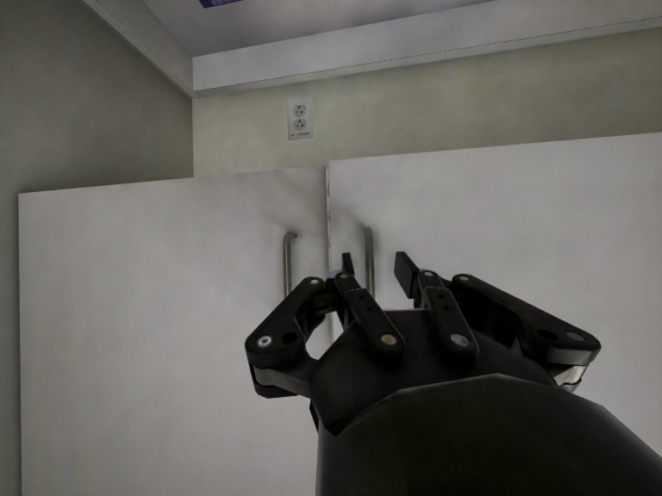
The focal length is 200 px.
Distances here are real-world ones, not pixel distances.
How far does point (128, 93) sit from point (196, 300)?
530 millimetres

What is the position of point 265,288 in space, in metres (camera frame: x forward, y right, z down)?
(0.234, -0.076, 0.046)

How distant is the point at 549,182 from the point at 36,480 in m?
0.718

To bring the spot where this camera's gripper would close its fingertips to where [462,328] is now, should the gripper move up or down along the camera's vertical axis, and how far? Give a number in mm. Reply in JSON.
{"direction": "down", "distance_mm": 19}

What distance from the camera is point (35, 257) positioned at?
28.3 centimetres

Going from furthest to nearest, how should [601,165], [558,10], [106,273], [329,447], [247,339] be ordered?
1. [558,10]
2. [106,273]
3. [601,165]
4. [247,339]
5. [329,447]

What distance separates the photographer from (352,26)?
0.522m

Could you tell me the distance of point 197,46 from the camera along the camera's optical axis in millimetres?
560

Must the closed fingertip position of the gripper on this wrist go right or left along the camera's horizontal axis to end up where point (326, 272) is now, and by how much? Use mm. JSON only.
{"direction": "left", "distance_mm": 40}

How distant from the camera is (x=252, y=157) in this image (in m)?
0.590

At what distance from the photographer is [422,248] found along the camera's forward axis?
0.201 m

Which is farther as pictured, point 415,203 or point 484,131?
point 484,131

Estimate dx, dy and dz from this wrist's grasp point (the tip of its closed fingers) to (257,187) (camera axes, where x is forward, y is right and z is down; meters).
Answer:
(0.062, -0.120, -0.082)

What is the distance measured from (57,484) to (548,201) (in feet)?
2.227

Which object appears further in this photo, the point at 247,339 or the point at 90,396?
the point at 90,396

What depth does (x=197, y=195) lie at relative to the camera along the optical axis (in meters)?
0.247

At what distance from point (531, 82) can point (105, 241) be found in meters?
0.892

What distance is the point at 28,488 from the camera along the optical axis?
281 mm

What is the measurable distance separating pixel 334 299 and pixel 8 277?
1.600 feet

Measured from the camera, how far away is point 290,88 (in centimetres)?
57.3

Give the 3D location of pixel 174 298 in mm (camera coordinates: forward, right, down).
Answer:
(251, -192, 62)

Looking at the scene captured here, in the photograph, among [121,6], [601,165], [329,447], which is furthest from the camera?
[121,6]

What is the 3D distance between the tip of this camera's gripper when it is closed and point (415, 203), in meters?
0.079

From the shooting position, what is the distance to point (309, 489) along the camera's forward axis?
224mm

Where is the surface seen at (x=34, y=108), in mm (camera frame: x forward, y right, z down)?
(317, -460, -218)

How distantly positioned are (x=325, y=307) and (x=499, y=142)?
2.061ft
